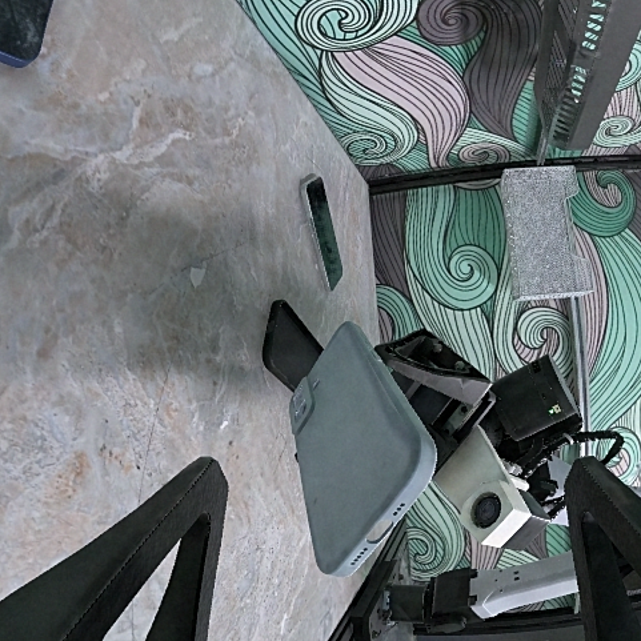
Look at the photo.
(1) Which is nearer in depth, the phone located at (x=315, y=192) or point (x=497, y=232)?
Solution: the phone located at (x=315, y=192)
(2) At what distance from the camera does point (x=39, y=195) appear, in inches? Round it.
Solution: 7 in
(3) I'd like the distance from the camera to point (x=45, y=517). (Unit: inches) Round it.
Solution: 6 in
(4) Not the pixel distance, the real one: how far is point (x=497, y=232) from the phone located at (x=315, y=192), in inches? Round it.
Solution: 19 in
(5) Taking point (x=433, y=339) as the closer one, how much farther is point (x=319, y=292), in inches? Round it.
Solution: 10 in
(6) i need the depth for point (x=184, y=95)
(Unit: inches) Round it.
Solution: 11 in
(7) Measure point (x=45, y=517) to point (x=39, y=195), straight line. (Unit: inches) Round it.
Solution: 6 in
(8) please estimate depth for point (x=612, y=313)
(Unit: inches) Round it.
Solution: 28 in
